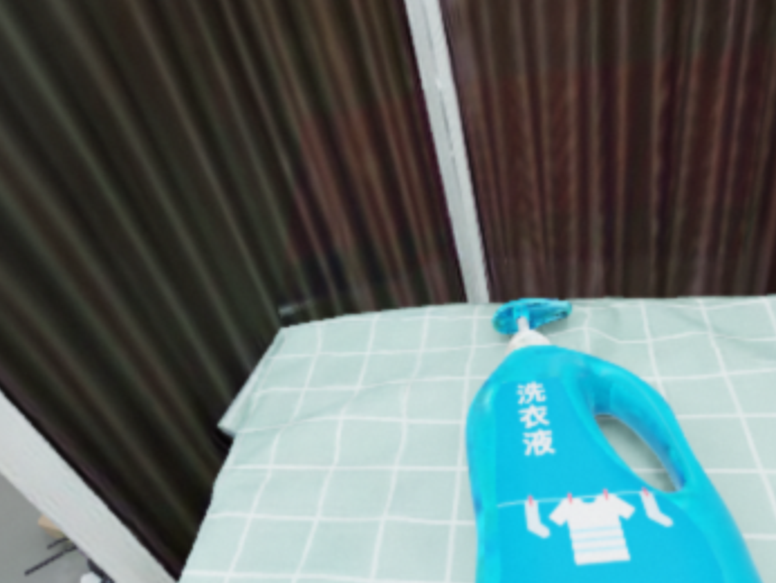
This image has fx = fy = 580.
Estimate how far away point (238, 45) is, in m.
0.501
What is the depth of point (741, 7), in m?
0.528
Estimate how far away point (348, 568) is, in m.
0.354
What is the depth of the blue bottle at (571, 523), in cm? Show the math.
Actual size ≈ 12.9 cm
Endpoints: (476, 527), (735, 518)
Size in the image = sqrt((735 - 476)^2 + (527 - 518)^2) = 259 px
Distance = focal length * actual size / size in the image = 580 * 12.9 / 259 = 28.9 cm
